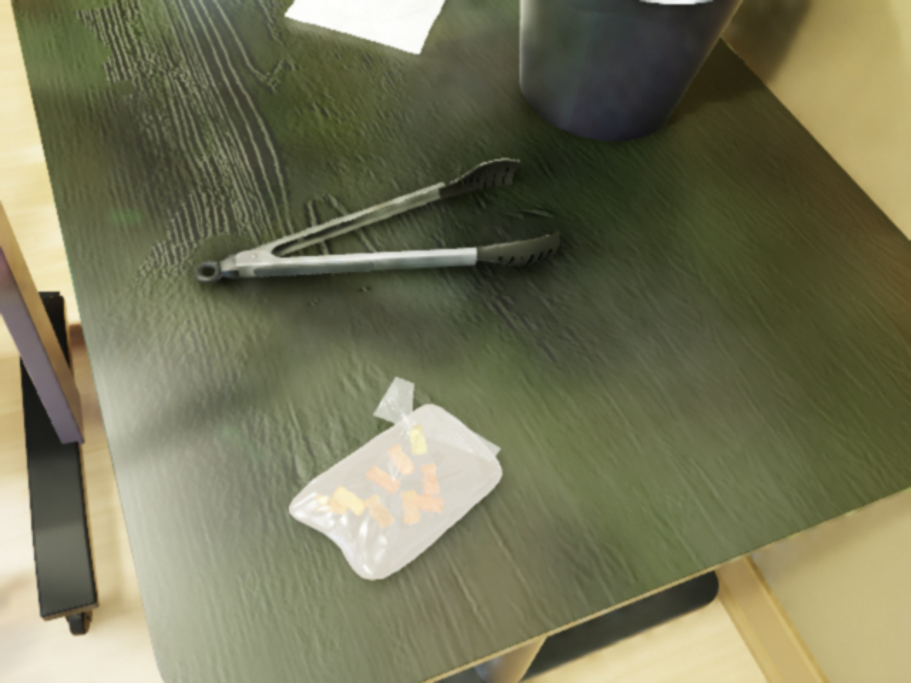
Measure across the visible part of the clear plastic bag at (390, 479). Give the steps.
True size ≈ 9.3 cm
Opposite edges: (357, 451), (448, 527)
Apparent size = sqrt((448 - 357)^2 + (527 - 451)^2) = 119 px
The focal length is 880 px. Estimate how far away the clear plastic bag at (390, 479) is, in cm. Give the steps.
Depth = focal length * true size / apparent size = 880 * 9.3 / 119 = 68.8 cm
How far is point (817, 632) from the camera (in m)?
1.230
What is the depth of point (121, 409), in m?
0.689
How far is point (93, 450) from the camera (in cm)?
142.9
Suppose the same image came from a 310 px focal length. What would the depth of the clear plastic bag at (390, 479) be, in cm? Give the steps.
Depth = focal length * true size / apparent size = 310 * 9.3 / 119 = 24.2 cm
